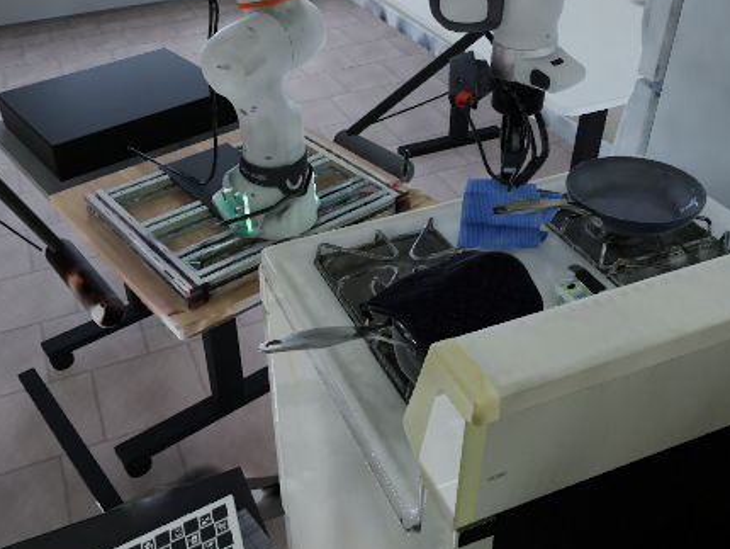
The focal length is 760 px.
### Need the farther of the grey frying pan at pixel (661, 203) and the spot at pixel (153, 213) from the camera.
The spot at pixel (153, 213).

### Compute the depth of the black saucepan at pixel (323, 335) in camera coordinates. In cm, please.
85.8 centimeters.

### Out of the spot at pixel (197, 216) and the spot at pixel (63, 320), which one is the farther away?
The spot at pixel (63, 320).

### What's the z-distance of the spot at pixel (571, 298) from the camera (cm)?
109.6 centimeters.

